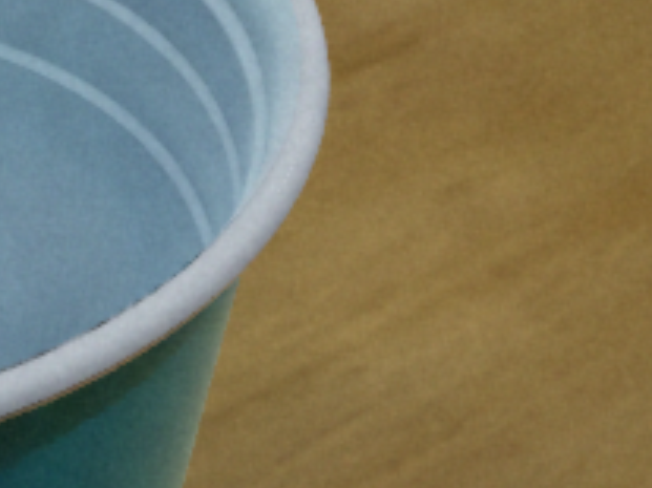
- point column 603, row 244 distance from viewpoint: 31.8 centimeters
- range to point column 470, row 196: 32.4 centimeters
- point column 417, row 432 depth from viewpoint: 28.0 centimeters
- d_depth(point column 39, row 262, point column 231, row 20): 3.9 centimeters
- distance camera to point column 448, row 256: 31.1 centimeters
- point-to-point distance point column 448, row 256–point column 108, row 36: 13.9 centimeters
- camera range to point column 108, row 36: 18.1 centimeters
